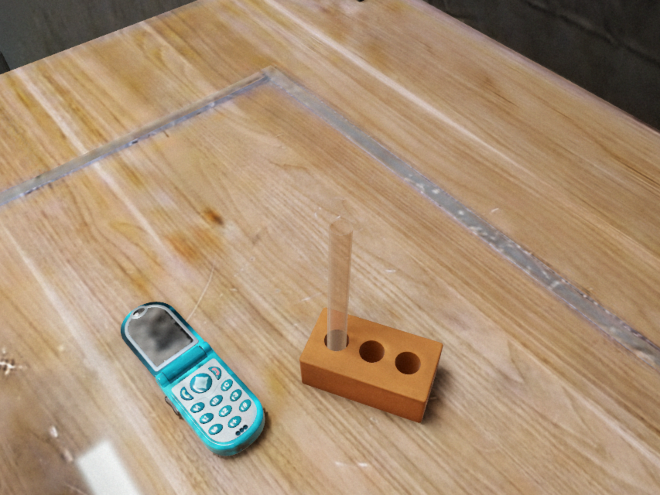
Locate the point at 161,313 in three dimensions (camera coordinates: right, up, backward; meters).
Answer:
(-0.143, -0.056, -0.519)

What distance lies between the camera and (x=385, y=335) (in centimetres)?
47.5

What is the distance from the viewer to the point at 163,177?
0.649 meters

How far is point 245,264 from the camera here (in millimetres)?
572

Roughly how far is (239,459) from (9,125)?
1.614 ft

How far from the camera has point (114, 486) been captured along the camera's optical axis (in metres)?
0.444

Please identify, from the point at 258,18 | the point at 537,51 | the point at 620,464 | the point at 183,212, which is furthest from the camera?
the point at 258,18

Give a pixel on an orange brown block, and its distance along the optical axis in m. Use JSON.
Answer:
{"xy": [401, 382], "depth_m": 0.449}

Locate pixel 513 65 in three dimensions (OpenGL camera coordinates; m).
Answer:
(0.234, 0.232, -0.769)

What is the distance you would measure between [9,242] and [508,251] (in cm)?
47.9

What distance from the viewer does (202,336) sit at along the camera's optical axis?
523mm

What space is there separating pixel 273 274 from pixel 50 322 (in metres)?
0.196

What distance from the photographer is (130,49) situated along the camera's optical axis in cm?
80.3

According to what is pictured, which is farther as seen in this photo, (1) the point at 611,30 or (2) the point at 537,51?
(2) the point at 537,51

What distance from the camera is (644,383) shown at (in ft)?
1.592

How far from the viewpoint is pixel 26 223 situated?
610 mm

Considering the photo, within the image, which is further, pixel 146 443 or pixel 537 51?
pixel 537 51

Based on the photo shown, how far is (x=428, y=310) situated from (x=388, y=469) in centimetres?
14.6

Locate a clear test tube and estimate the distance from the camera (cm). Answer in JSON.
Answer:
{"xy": [338, 336], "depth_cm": 46.1}

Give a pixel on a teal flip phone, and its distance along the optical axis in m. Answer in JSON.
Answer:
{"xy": [214, 382], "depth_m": 0.474}
